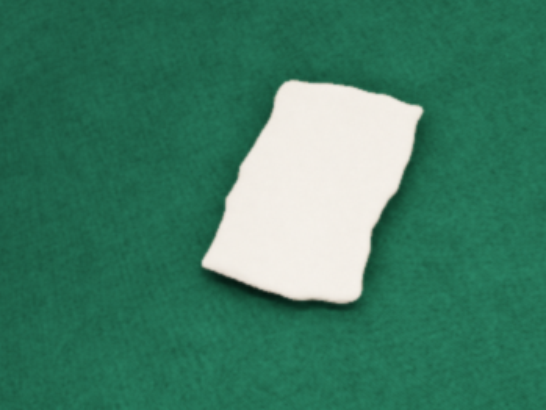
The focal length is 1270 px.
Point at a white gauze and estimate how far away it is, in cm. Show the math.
Position in the image: (302, 174)
Endpoints: (242, 162), (381, 212)
Span in the image = √((381 - 242)² + (212 - 162)²) = 148 px
Physical span ≈ 4.6 cm
Distance = focal length × physical span / span in the image = 1270 × 4.6 / 148 = 39.5 cm
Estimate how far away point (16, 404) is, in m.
0.37
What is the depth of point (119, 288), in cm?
38.4
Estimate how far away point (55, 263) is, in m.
0.39
